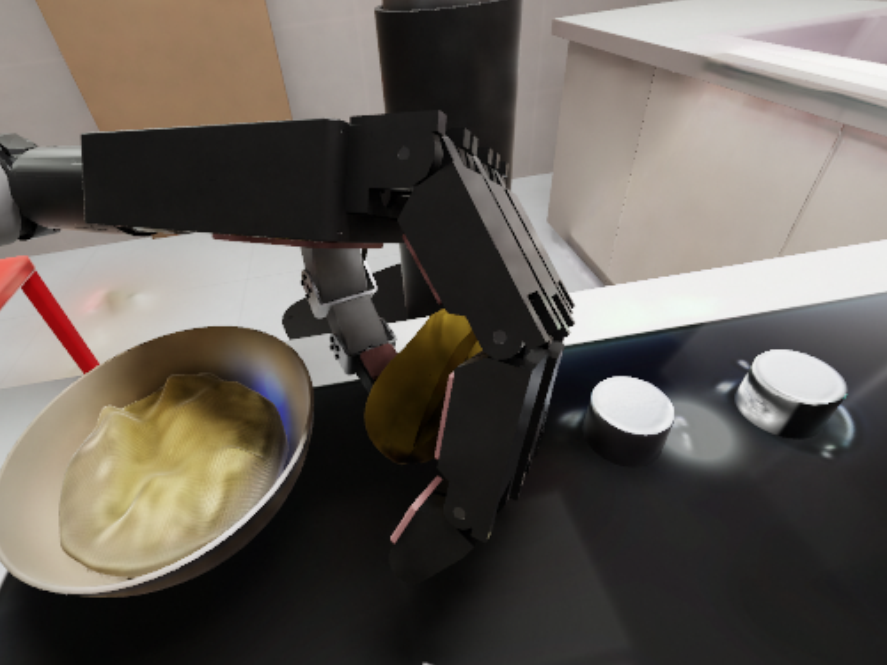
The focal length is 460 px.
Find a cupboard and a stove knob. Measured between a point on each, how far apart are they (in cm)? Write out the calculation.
Cupboard: at (591, 86), depth ≈ 140.0 cm
Stove knob: at (790, 385), depth ≈ 23.4 cm
Offset across the image ≈ 83.4 cm
Depth offset = 140.0 − 23.4 = 116.6 cm
Total distance = √(offset across the image² + depth offset²) = √(83.4² + 116.6²) = 143.4 cm
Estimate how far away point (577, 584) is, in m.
0.200
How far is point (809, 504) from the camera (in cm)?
21.6
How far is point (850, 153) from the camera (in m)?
0.722
